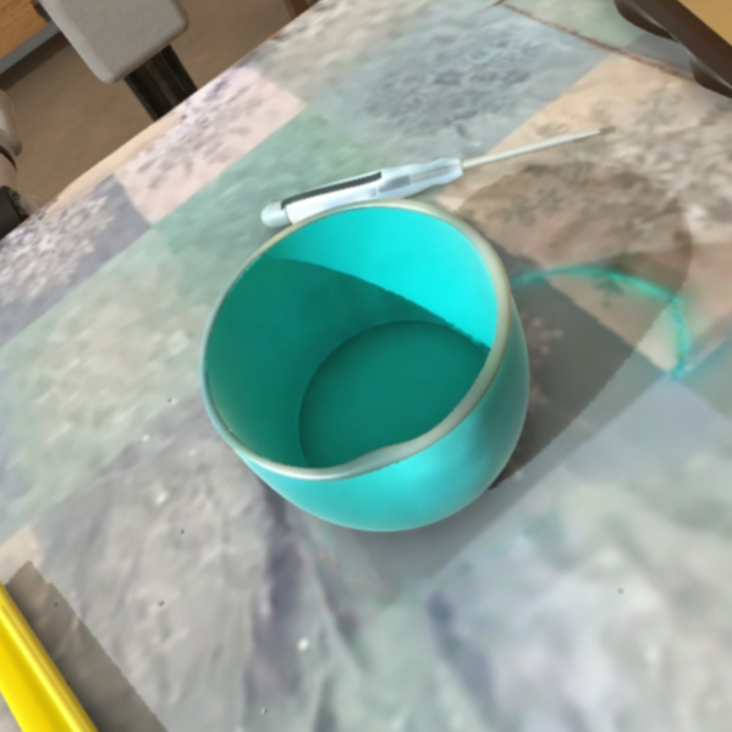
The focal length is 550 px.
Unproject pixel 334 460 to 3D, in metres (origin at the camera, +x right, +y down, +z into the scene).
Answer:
(-0.010, 0.026, 0.161)

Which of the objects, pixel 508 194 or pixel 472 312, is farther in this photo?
pixel 508 194

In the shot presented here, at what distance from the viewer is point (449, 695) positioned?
0.130m

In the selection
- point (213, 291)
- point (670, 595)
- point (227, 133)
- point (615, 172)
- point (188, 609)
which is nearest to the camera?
point (670, 595)

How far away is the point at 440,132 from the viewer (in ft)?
0.720

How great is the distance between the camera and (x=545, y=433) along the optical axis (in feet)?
0.497

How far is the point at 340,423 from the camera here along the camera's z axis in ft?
0.546

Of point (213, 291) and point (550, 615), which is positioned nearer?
point (550, 615)

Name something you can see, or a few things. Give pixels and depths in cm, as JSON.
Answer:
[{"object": "small screwdriver", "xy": [367, 183], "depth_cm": 20.0}, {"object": "turquoise round container", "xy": [346, 352], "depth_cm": 17.8}]

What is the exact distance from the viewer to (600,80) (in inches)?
8.14

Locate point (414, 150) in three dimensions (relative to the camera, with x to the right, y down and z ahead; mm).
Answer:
(18, -87, 219)

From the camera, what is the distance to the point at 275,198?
0.231 m

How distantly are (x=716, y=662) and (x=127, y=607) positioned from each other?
14.7cm

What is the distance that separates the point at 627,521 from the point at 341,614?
73 millimetres

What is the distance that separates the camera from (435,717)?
0.423 feet

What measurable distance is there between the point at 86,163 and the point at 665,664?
203.3 cm

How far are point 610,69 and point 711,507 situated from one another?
6.37 inches

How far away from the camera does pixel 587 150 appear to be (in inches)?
7.58
